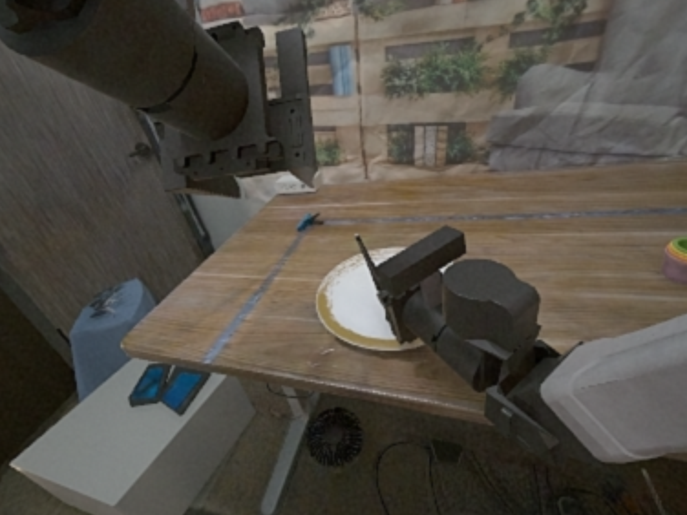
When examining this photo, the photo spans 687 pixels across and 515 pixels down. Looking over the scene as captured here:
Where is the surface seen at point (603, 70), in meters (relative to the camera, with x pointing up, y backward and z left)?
(0.441, -0.762, -0.601)

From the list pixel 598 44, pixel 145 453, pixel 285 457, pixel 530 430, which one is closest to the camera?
pixel 530 430

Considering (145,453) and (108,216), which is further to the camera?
(108,216)

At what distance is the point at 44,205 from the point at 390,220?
5.619 feet

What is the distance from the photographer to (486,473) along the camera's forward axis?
1.095 m

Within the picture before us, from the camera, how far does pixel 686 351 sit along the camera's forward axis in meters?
0.161

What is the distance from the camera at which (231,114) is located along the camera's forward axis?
19.1 centimetres

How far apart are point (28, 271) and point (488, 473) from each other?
2.067 m

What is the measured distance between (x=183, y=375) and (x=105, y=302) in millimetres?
719

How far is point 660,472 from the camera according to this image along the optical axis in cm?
103.6

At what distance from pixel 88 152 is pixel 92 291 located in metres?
0.757

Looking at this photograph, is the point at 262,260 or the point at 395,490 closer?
the point at 262,260

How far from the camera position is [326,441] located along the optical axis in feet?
3.939

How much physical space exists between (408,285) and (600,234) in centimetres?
51.8

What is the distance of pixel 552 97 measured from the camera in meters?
0.806

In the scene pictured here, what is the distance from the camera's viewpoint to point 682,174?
2.459 feet

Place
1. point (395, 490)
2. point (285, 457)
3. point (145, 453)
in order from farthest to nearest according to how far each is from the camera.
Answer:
1. point (285, 457)
2. point (395, 490)
3. point (145, 453)

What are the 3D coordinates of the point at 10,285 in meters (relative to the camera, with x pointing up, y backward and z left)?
(-0.120, -1.354, 1.486)

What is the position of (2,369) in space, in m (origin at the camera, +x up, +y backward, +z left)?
(-0.472, -1.312, 1.458)

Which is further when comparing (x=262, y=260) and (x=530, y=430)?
(x=262, y=260)

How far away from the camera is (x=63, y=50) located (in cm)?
10.6

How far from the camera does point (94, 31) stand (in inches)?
4.17

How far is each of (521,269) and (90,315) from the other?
184.8cm
